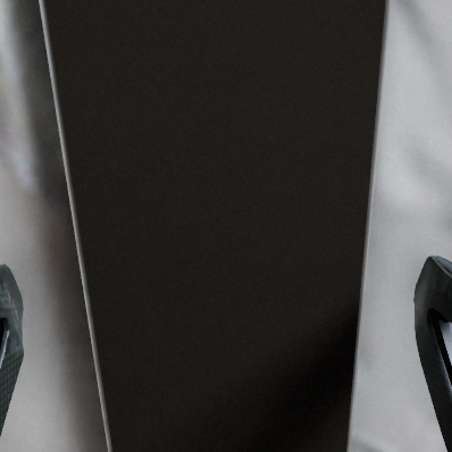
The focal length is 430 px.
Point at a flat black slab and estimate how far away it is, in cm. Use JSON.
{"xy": [256, 271], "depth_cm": 10.7}
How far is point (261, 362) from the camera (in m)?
0.115
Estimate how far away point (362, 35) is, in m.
0.092
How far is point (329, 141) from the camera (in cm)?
9.8
